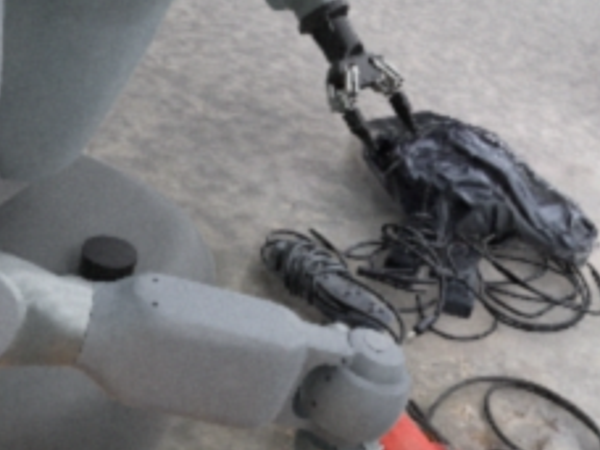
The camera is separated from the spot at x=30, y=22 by 92 centimetres.
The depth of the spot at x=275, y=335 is 85 centimetres.
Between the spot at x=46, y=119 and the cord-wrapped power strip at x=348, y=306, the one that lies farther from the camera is the cord-wrapped power strip at x=348, y=306.
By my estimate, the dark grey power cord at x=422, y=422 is 135 centimetres from the camera.
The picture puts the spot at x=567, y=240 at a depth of 191 centimetres.
